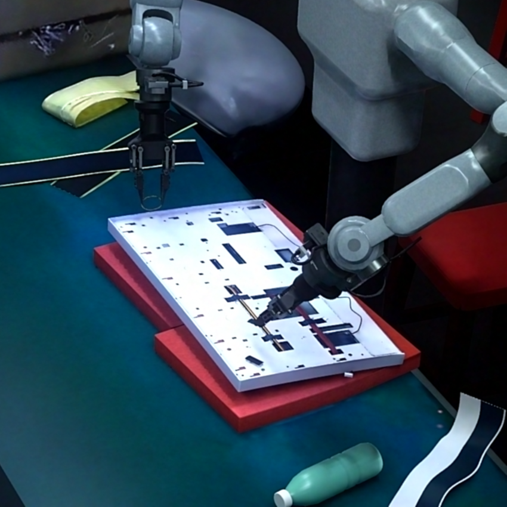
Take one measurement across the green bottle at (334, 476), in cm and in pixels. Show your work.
Actual size ≈ 6.0 cm
Opposite edges: (326, 459), (342, 491)
Size in the image = √((342 - 326)² + (491 - 459)²) = 36 px
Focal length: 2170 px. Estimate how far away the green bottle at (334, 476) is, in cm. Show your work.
Distance from the camera = focal length × actual size / size in the image = 2170 × 6.0 / 36 = 361.7 cm
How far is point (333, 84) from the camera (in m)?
4.099
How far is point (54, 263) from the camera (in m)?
4.212
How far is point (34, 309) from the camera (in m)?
4.075
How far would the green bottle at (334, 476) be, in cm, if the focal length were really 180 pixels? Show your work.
Distance from the camera = focal length × actual size / size in the image = 180 × 6.0 / 36 = 30.0 cm
